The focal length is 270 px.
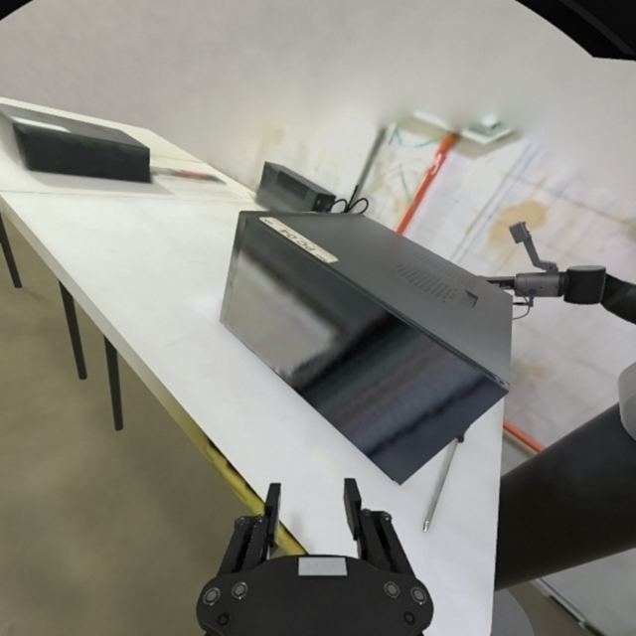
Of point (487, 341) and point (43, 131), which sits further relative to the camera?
point (43, 131)

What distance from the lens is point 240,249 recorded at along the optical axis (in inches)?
13.64

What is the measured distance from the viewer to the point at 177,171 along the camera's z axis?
3.062 ft

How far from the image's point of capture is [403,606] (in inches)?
4.01

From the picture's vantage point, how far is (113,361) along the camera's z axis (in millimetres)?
737

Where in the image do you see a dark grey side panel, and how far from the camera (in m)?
(459, 293), 0.377 m

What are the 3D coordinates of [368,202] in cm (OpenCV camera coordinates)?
(16.6, -38.2, 88.9)

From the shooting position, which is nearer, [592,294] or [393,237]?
[393,237]

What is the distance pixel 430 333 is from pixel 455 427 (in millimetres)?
91

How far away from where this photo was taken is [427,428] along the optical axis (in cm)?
26.7

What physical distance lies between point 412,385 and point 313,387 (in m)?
0.129

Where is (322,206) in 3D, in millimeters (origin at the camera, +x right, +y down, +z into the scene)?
(14, -347, 836)

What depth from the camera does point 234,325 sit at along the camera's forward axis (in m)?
0.403

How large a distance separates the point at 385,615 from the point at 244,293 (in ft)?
1.077

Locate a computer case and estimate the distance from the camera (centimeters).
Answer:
(423,381), 25.5 centimeters

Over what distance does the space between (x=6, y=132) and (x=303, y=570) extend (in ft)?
3.100

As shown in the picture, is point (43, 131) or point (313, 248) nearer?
point (313, 248)

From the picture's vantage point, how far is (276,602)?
0.101 m

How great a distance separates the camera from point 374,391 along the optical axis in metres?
0.291
